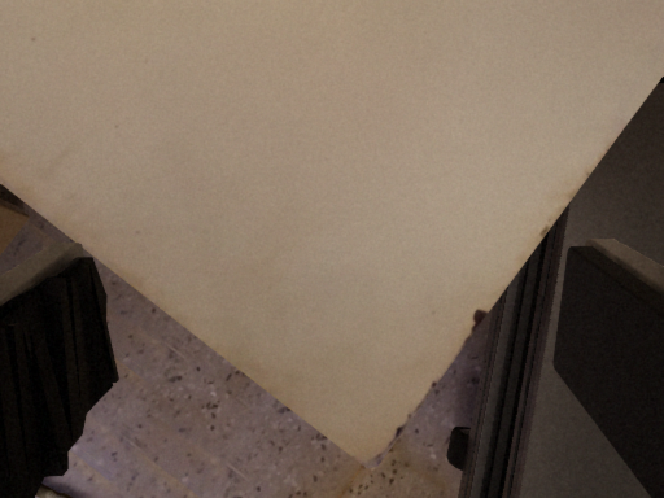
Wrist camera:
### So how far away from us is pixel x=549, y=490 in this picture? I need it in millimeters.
Approximately 478 mm

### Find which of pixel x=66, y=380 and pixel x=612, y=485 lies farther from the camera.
Pixel x=612, y=485

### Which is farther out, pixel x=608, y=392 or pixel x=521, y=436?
Pixel x=521, y=436

